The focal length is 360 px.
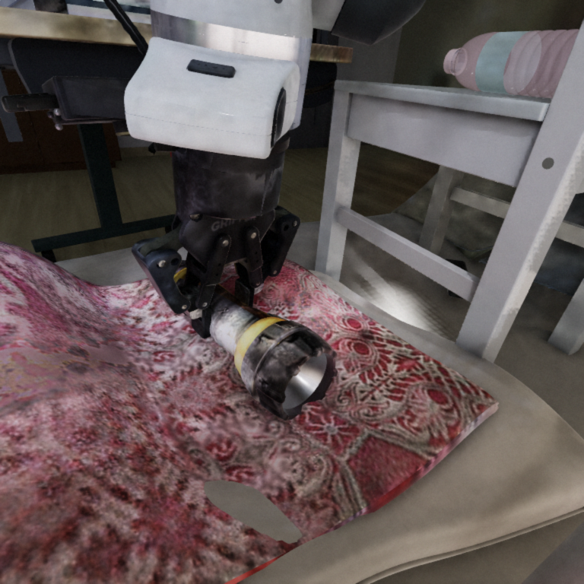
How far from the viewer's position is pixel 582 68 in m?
0.231

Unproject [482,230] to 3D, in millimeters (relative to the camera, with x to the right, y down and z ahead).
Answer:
(357, -115, 674)

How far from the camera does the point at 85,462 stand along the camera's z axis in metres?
0.183

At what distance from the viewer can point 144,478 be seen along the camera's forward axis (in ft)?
0.631

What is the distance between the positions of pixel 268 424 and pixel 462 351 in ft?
0.678

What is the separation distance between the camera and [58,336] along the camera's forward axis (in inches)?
9.79

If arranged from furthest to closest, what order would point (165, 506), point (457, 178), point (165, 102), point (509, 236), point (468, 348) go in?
point (457, 178) → point (468, 348) → point (509, 236) → point (165, 506) → point (165, 102)

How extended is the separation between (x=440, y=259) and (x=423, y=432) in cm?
18.7

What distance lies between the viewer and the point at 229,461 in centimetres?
23.7

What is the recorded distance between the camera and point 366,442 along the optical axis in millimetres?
242

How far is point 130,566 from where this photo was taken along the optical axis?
15.3 centimetres

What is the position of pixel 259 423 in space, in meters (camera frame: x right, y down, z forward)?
(-0.023, 0.096, 0.262)

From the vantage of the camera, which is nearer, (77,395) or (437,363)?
(77,395)

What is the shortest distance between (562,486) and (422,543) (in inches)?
4.71

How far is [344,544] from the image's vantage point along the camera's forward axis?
19.0 centimetres

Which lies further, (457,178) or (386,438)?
(457,178)

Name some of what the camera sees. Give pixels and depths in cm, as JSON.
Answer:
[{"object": "white chair", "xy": [508, 144], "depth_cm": 28.5}]

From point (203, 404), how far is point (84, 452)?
8.9cm
